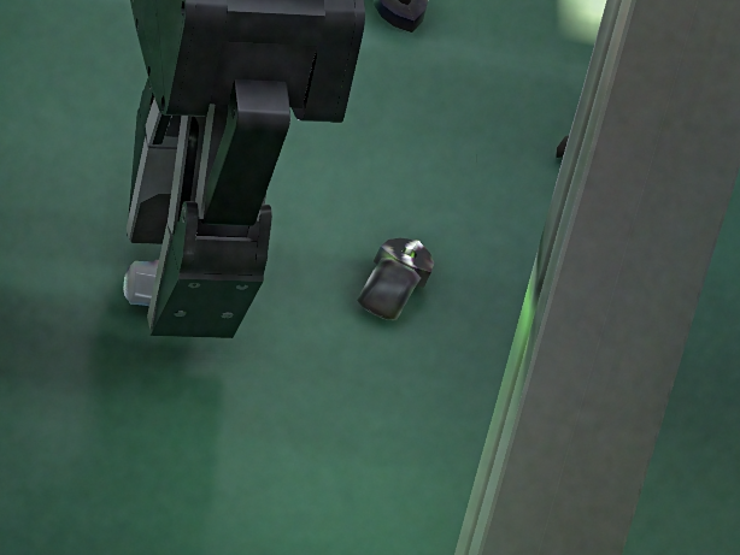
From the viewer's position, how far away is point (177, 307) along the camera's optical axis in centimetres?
138.7

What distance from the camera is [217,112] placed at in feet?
4.430

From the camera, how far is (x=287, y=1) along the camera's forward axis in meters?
1.322

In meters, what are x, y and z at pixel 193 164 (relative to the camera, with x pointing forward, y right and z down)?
(1.369, -0.052, -0.034)

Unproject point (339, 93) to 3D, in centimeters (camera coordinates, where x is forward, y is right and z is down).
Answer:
(133.9, -0.9, -5.3)

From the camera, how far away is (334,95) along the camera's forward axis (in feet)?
4.395

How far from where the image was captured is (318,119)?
4.411 feet

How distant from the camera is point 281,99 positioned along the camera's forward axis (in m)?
1.332

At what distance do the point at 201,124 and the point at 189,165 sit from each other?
13mm

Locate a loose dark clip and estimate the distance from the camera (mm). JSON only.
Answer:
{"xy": [392, 3], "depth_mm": 1572}

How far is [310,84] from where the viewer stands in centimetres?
133.6

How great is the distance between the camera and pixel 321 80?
1.335 meters
